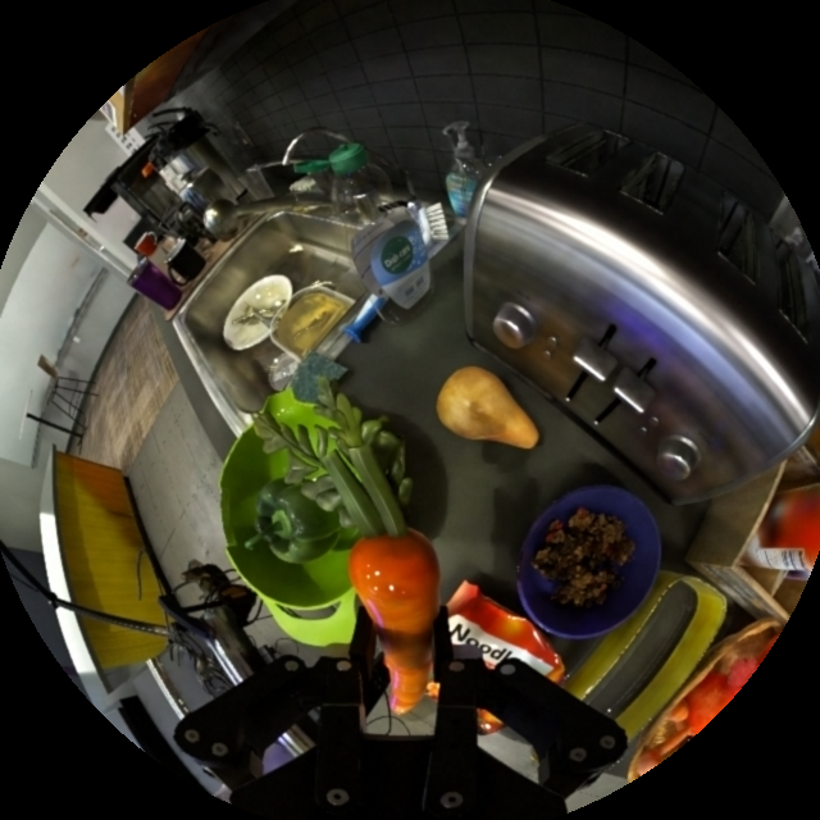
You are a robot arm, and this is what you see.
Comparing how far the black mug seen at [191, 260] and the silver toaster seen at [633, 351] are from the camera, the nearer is the silver toaster.
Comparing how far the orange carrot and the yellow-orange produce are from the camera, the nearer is the orange carrot.
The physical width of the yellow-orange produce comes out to 5.5 centimetres.
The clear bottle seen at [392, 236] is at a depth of 25.5 centimetres.
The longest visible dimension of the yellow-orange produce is 9.9 centimetres.
